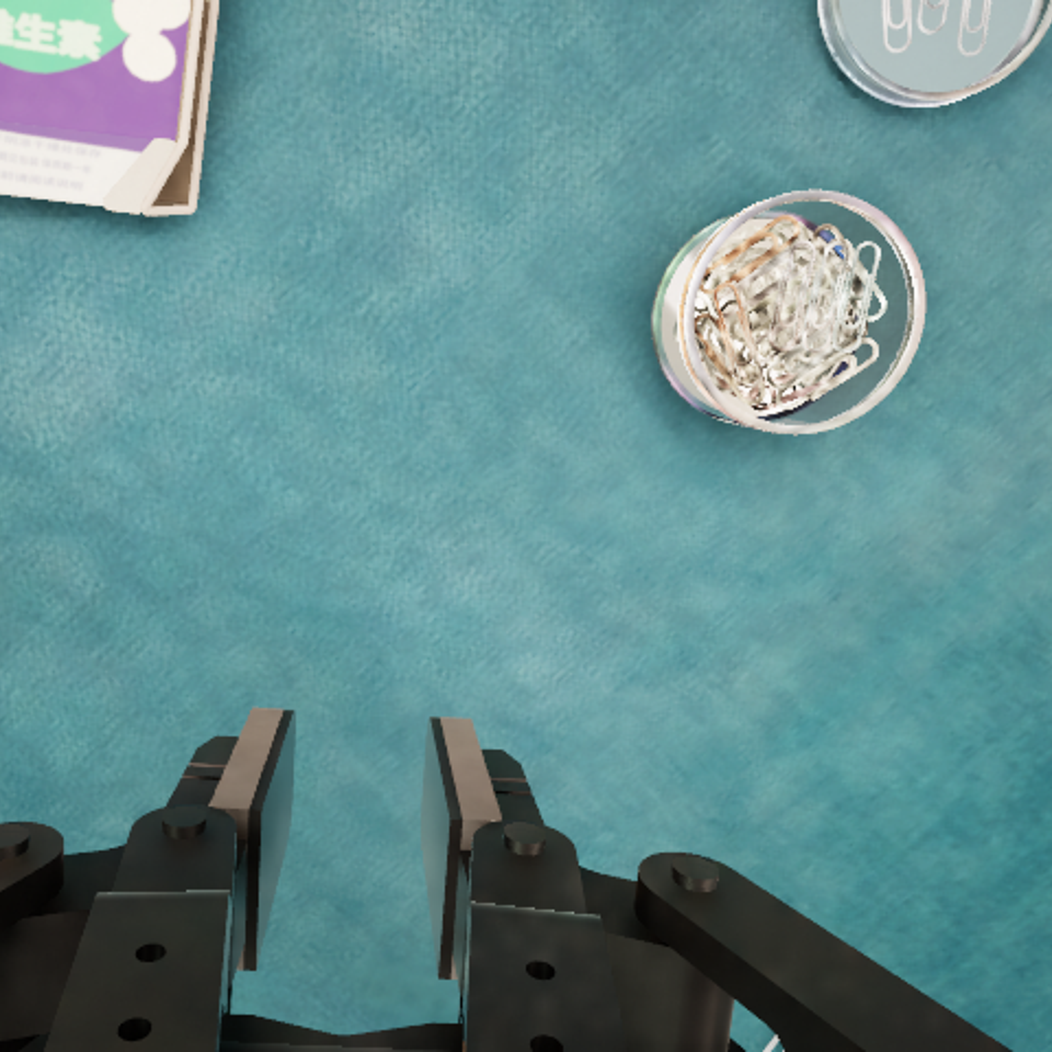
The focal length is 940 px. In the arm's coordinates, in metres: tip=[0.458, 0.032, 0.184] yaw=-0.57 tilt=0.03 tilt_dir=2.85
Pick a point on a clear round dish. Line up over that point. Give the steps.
Clear round dish: at (934, 60)
Going straight down, the gripper lands at: (381, 578)
Offset right in the image: about 0.142 m
Offset up in the image: about 0.151 m
Image right, in the arm's axes = (cos(yaw), sin(yaw)) = (cos(-0.57), sin(-0.57)) = (0.842, -0.540)
Image up, in the arm's axes = (-sin(yaw), cos(yaw)) = (0.540, 0.842)
Move = offset right * image right + offset up * image up = 0.142 * (0.842, -0.540) + 0.151 * (0.540, 0.842) = (0.201, 0.050) m
Goal = tip + move = (0.458, 0.032) + (0.201, 0.050) = (0.659, 0.082) m
Length of the move = sqrt(0.201^2 + 0.050^2) = 0.207 m
Lined up before moving (within 0.02 m)? 0.207 >= 0.02, so no
